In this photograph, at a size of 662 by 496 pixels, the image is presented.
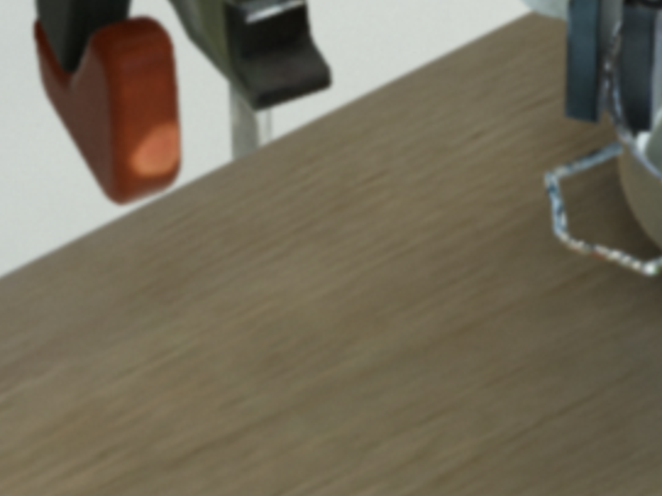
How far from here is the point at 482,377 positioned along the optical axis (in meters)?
1.113

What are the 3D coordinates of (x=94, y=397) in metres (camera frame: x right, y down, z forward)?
(-0.051, 0.032, 1.110)

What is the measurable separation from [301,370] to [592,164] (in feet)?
0.251

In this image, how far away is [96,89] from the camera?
1.368 m

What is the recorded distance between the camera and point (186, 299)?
113.2 cm

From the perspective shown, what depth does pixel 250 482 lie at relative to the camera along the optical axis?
1091mm

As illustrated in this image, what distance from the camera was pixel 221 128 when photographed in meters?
2.247

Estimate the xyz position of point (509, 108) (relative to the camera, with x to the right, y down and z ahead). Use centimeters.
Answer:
(4.0, -3.2, 117.6)

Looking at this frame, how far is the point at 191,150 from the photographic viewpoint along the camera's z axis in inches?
88.07

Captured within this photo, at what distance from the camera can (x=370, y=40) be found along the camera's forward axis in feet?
7.509

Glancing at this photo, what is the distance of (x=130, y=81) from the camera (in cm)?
135.6

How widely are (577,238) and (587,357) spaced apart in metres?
0.038

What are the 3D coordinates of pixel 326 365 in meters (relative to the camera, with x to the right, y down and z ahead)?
(-0.001, 0.025, 1.116)

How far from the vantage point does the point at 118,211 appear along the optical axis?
2.209 meters
